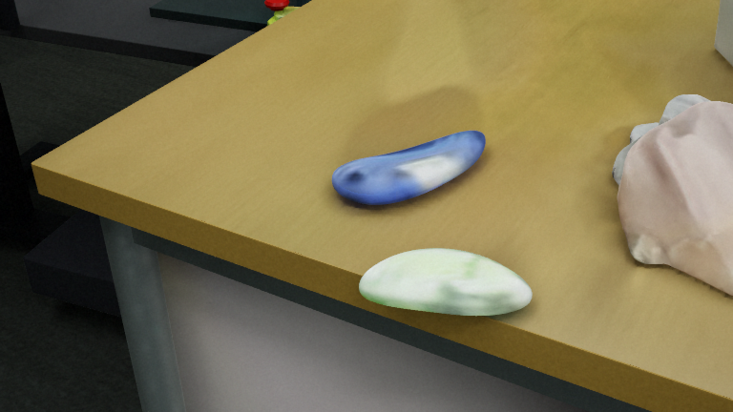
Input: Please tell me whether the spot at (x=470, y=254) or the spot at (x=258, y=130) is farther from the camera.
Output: The spot at (x=258, y=130)
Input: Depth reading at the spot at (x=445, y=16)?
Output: 41.0 inches
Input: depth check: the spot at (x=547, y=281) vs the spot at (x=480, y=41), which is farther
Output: The spot at (x=480, y=41)
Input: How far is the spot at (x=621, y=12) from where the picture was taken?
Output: 41.0 inches
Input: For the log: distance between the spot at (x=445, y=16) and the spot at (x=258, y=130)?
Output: 13.2 inches
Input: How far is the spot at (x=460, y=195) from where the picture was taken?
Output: 28.1 inches
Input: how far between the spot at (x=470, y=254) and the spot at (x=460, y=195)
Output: 4.2 inches
